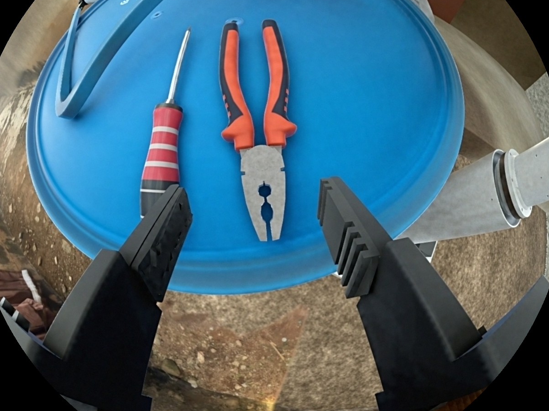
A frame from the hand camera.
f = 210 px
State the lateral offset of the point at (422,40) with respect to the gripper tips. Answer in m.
0.248 metres to the right.
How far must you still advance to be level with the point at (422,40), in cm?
20.3 centimetres.
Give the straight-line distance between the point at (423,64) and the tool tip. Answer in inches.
11.0 inches.
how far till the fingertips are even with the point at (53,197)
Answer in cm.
7.3 centimetres.
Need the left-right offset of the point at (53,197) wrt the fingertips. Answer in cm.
25.0 centimetres to the left.
